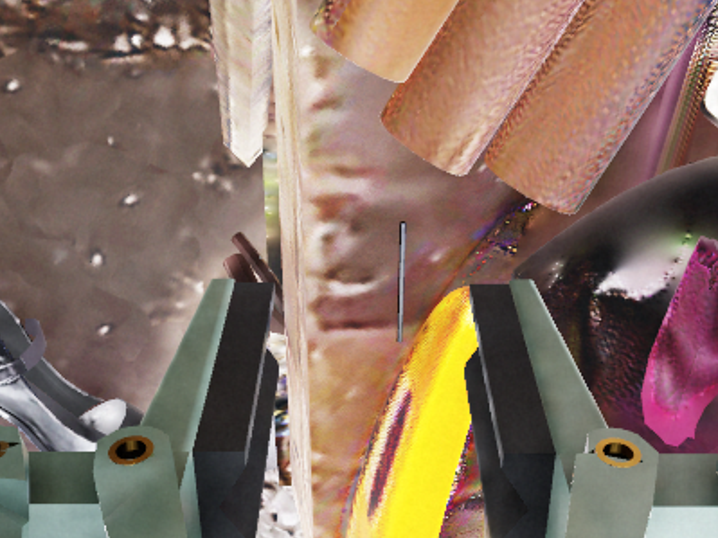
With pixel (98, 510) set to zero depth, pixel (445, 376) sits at 11.3 cm.
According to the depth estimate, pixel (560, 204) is 21.3 cm from the camera.
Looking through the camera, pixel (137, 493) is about 11.9 cm away.
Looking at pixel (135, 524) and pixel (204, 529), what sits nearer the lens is pixel (135, 524).
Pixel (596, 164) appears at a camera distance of 21.1 cm.
